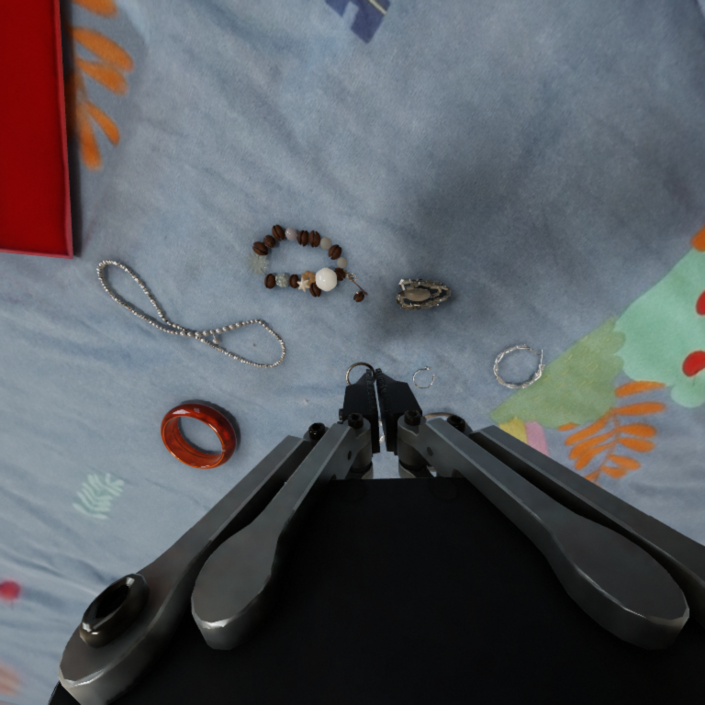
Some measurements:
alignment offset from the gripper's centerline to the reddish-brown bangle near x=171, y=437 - left 205 millimetres and down 91 millimetres
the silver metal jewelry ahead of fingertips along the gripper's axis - 45 millimetres
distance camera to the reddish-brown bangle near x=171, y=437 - 215 millimetres
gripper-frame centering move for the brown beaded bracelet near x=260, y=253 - left 89 millimetres and up 84 millimetres
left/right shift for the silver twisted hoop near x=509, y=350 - right 121 millimetres
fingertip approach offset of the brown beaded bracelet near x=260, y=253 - 48 millimetres
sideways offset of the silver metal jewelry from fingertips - right 33 millimetres
